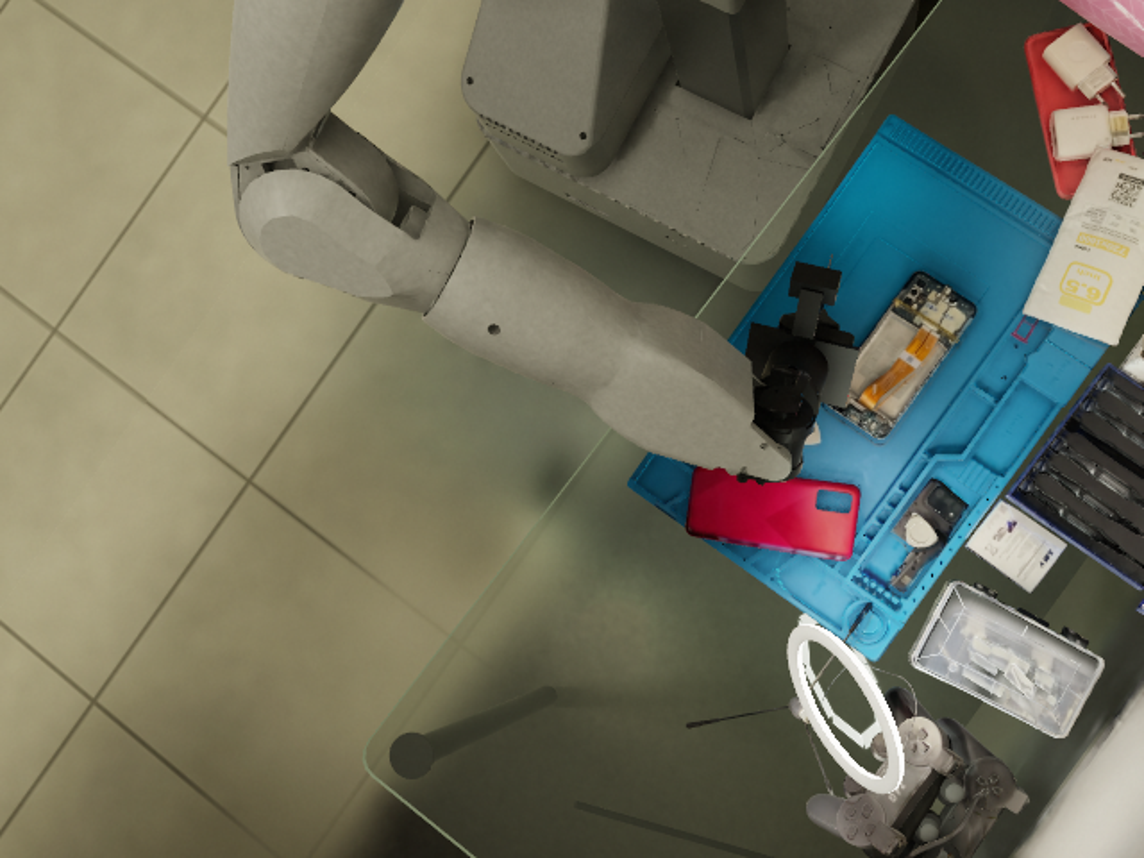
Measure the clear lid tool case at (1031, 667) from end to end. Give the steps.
True span ≈ 15.9 cm
Endpoints: (927, 616), (1088, 696)
Apparent span = √((1088 − 927)² + (696 − 616)²) = 180 px
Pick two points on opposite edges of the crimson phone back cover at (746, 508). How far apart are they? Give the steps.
True span ≈ 16.7 cm
Endpoints: (688, 500), (855, 524)
Apparent span = √((855 − 688)² + (524 − 500)²) = 169 px
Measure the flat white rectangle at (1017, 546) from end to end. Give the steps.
True span ≈ 7.6 cm
Endpoints: (983, 521), (1049, 569)
Apparent span = √((1049 − 983)² + (569 − 521)²) = 82 px
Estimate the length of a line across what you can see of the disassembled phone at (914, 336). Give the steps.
True span ≈ 16.6 cm
Endpoints: (854, 423), (950, 286)
Apparent span = √((950 − 854)² + (423 − 286)²) = 167 px
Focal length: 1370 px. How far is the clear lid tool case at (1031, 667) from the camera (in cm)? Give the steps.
Depth = focal length × true span / apparent span = 1370 × 15.9 / 180 = 121.0 cm
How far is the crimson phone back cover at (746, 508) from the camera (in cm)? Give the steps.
Depth = focal length × true span / apparent span = 1370 × 16.7 / 169 = 135.4 cm
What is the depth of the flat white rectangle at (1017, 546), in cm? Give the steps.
Depth = focal length × true span / apparent span = 1370 × 7.6 / 82 = 127.0 cm
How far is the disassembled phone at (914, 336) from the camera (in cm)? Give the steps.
Depth = focal length × true span / apparent span = 1370 × 16.6 / 167 = 136.2 cm
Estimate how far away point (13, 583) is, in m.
2.330
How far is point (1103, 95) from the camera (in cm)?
136.1
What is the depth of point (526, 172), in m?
2.115
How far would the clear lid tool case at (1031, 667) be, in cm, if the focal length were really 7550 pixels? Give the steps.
Depth = focal length × true span / apparent span = 7550 × 15.9 / 180 = 666.9 cm
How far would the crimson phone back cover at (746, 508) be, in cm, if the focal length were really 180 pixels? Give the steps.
Depth = focal length × true span / apparent span = 180 × 16.7 / 169 = 17.8 cm
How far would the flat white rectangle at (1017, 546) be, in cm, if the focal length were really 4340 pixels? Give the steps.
Depth = focal length × true span / apparent span = 4340 × 7.6 / 82 = 402.2 cm
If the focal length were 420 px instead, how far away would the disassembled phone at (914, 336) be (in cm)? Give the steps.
Depth = focal length × true span / apparent span = 420 × 16.6 / 167 = 41.7 cm
